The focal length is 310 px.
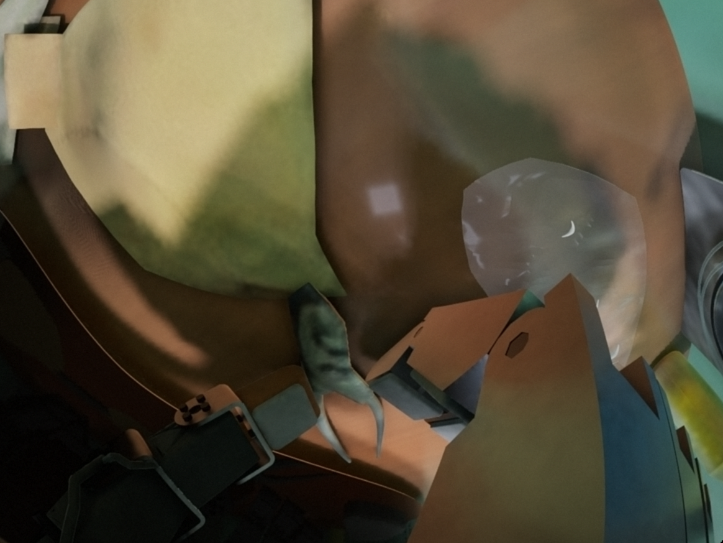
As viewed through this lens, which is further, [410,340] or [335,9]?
[410,340]

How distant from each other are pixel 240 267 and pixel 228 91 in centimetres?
6.3

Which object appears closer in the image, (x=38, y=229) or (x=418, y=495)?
(x=38, y=229)

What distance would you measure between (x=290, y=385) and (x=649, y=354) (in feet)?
0.720

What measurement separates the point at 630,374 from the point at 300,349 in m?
0.117

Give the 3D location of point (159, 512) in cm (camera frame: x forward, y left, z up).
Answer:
(7.3, 7.3, -8.8)

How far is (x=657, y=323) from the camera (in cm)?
12.6

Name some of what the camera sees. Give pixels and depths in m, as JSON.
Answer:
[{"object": "pliers", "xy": [330, 355], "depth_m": 0.130}]

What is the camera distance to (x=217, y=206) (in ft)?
0.308

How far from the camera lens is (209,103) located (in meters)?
0.070

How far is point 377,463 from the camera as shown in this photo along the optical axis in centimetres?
20.6

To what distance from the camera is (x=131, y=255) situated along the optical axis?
11.5 cm

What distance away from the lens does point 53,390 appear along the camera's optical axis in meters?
0.093

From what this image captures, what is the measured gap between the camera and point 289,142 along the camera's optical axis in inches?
3.13

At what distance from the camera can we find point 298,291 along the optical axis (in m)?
0.115

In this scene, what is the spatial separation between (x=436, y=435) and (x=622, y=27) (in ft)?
0.755

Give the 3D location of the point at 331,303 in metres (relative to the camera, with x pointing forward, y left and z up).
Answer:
(0.125, 0.012, -0.013)

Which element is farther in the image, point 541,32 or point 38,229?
point 38,229
